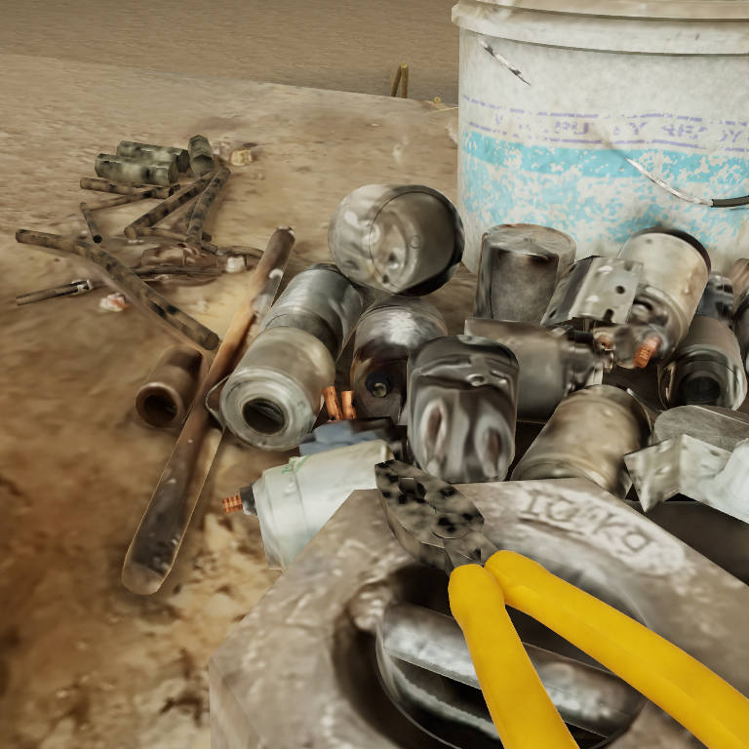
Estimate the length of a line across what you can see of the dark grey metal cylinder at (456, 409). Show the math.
Real size: about 5.5 cm
Edge pixels: (407, 409), (516, 409)
Size in the image = 516 - 407 = 109 px
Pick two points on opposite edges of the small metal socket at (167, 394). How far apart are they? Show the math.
Real size: about 5.5 cm
Edge pixels: (150, 424), (195, 349)
Size in the image = sqrt((195 - 150)^2 + (424 - 349)^2) = 87 px
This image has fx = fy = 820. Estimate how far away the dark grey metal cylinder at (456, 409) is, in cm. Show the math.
Distance from the camera = focal length * real size / size in the image = 820 * 5.5 / 109 = 41.4 cm
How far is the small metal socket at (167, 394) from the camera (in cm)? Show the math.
Distance from the camera = focal length * real size / size in the image = 820 * 5.5 / 87 = 51.8 cm
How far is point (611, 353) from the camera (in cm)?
46.7
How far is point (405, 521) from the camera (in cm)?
27.2
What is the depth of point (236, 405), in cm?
46.0
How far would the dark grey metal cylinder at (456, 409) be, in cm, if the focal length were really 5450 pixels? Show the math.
Distance from the camera = focal length * real size / size in the image = 5450 * 5.5 / 109 = 275.0 cm
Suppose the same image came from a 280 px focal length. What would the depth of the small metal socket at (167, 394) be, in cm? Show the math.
Distance from the camera = focal length * real size / size in the image = 280 * 5.5 / 87 = 17.7 cm
